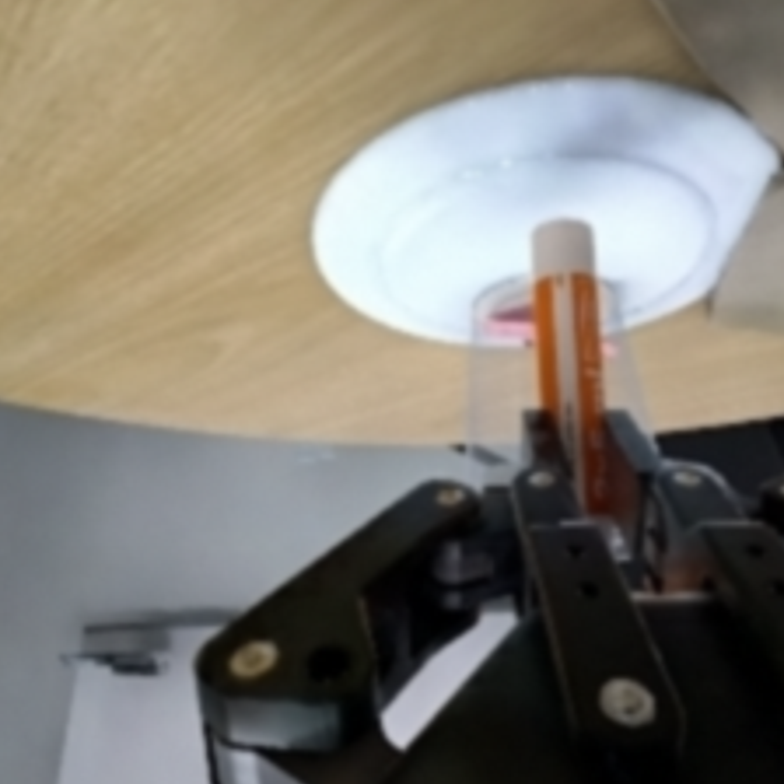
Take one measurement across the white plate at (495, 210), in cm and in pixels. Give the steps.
True span ≈ 16.6 cm
Edge pixels: (311, 227), (762, 187)
Apparent span = √((762 − 311)² + (227 − 187)²) = 453 px
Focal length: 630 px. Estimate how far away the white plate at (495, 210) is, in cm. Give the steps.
Depth = focal length × true span ÷ apparent span = 630 × 16.6 ÷ 453 = 23.1 cm
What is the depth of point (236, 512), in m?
1.581
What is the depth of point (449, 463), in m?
1.405
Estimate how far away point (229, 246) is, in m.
0.258
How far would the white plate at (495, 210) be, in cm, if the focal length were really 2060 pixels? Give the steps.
Depth = focal length × true span ÷ apparent span = 2060 × 16.6 ÷ 453 = 75.5 cm
